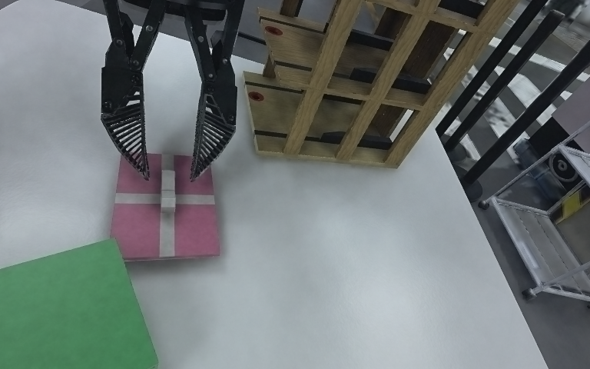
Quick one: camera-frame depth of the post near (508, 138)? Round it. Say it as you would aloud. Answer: One hundred seventy centimetres.
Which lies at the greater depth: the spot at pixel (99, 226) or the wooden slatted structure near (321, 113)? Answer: The wooden slatted structure near (321, 113).
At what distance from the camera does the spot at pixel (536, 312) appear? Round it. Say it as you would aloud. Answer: One hundred forty-five centimetres.
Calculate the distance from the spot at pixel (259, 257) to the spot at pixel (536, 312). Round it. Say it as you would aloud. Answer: One hundred sixty-seven centimetres.
